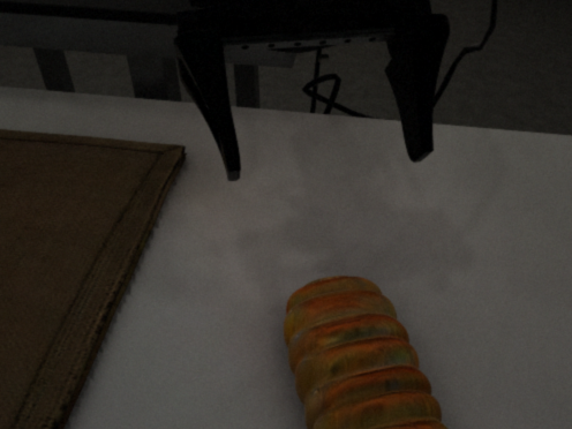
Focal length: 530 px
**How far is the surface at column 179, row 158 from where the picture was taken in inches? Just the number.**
17.9

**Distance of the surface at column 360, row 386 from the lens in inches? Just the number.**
9.7

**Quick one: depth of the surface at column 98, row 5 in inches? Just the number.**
21.2

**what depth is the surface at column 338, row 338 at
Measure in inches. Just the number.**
10.8

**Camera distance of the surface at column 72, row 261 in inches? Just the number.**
14.0

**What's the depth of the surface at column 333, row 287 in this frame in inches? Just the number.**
12.0

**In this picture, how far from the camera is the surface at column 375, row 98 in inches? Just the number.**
84.8

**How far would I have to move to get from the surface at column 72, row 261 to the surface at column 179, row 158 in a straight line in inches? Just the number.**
5.4

